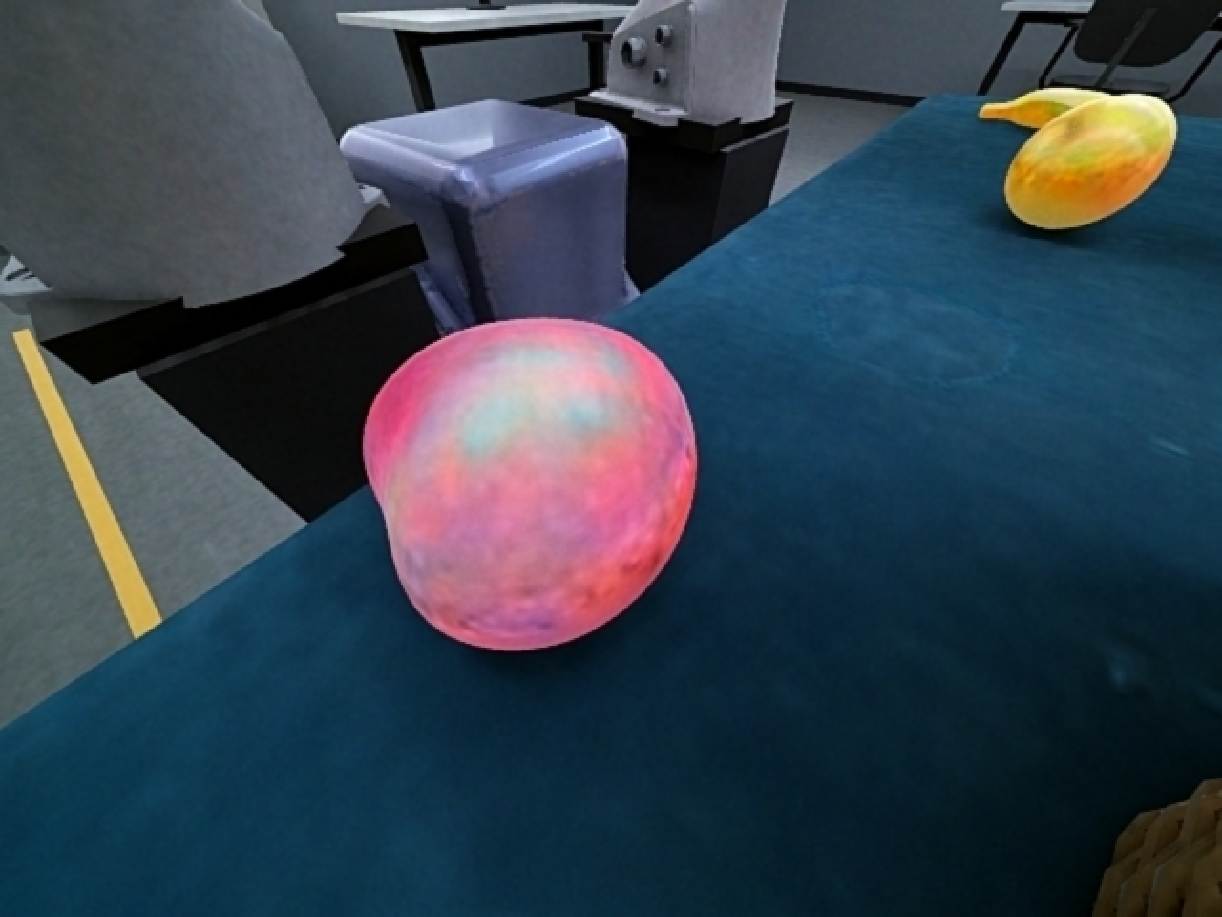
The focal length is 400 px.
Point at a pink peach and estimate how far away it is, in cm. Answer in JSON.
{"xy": [485, 486], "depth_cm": 6.1}
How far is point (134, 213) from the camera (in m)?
0.166
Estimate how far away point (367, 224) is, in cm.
23.9
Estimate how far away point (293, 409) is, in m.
0.236
